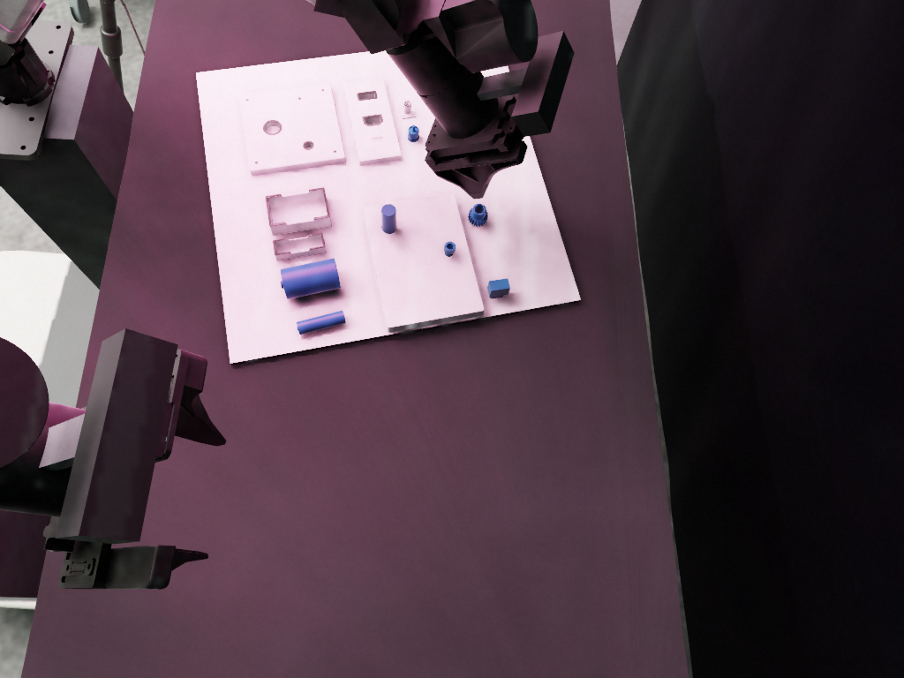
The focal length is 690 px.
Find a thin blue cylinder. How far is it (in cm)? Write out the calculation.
Pixel: (301, 325)
Opposite edges: (297, 328), (344, 316)
Size in the image = √((344 - 297)² + (328 - 316)²) = 49 px
True size ≈ 5.0 cm
Depth = focal length · true size / size in the image = 690 · 5.0 / 49 = 70.4 cm
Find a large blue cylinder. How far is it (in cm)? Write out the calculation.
Pixel: (306, 274)
Opposite edges: (280, 285), (338, 272)
Size in the image = √((338 - 280)² + (285 - 272)²) = 59 px
True size ≈ 6.2 cm
Depth = focal length · true size / size in the image = 690 · 6.2 / 59 = 72.5 cm
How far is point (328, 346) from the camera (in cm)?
73.2
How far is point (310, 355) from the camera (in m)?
0.73
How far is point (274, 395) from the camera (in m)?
0.71
